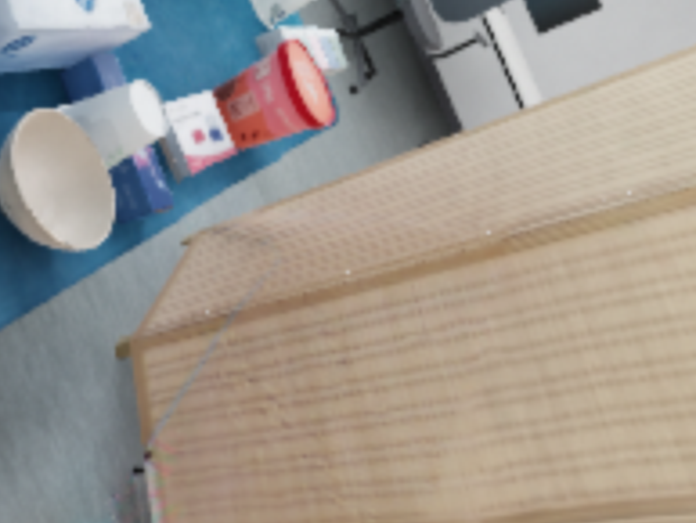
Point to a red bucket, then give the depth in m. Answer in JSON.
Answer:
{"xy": [272, 106], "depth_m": 0.964}

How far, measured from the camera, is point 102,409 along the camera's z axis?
5.749 ft

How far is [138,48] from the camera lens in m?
0.864

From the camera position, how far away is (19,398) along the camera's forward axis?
4.990ft

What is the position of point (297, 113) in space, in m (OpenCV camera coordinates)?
(-0.068, -0.180, 0.965)

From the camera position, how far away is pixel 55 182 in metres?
0.636

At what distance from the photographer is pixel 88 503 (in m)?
1.629

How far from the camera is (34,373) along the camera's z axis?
157.8 cm

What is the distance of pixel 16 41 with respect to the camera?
1.805 feet

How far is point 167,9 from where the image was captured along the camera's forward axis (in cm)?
96.2

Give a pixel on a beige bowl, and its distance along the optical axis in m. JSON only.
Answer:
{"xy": [45, 182], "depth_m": 0.629}

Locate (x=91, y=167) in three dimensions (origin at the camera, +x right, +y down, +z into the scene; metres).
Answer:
(-0.221, -0.079, 0.643)
